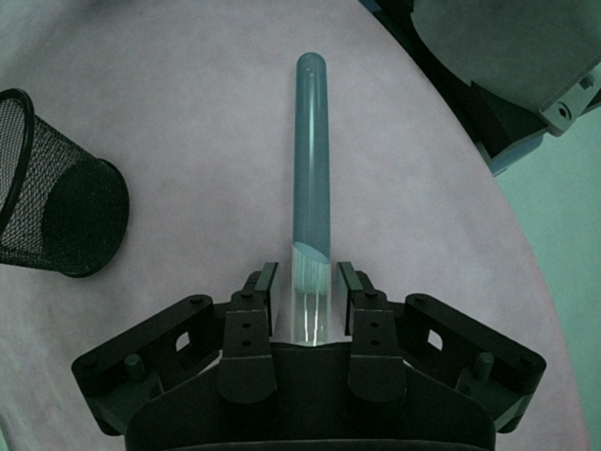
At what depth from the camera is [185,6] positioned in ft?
0.71

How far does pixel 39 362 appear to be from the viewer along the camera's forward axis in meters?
0.16

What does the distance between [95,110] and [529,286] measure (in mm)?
344

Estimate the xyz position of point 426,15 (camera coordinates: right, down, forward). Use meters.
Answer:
(0.087, -0.146, 0.166)

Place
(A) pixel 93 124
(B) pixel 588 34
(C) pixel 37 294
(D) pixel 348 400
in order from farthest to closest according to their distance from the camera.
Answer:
(A) pixel 93 124
(C) pixel 37 294
(B) pixel 588 34
(D) pixel 348 400

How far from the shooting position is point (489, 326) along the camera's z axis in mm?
158

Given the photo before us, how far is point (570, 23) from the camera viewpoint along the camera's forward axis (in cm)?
9.2

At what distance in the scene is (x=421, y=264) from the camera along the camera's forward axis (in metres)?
0.17

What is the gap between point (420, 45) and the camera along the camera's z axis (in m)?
0.20

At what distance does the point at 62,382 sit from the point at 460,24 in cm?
35.9

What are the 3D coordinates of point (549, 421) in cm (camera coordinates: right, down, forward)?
(18.4, 14.5, 14.0)

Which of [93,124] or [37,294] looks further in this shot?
[93,124]

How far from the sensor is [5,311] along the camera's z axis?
0.16 meters

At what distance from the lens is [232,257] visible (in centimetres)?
17.0

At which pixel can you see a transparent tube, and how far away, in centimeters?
(311, 324), 14.3 centimeters

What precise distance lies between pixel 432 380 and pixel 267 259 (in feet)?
0.39

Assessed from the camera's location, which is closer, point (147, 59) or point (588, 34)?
point (588, 34)

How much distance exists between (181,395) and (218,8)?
0.28 meters
